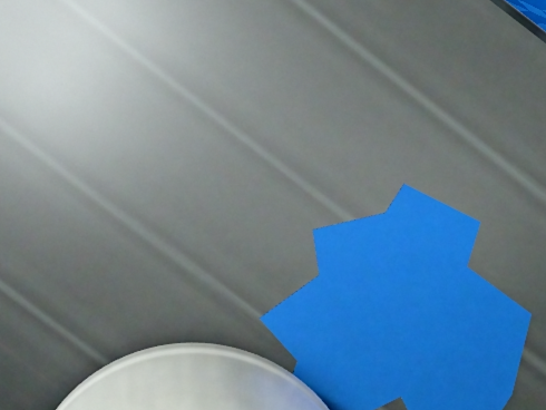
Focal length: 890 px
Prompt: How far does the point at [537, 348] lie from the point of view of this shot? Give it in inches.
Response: 4.3 inches

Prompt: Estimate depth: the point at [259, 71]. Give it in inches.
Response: 4.0 inches

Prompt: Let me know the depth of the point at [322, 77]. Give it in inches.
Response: 4.1 inches

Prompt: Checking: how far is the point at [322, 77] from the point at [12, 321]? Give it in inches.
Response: 1.8 inches

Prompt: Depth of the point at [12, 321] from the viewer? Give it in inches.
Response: 4.1 inches

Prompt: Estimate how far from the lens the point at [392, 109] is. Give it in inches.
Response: 4.1 inches

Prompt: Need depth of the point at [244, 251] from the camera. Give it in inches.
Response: 4.1 inches

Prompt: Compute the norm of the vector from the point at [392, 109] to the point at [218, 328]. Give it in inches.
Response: 1.3 inches

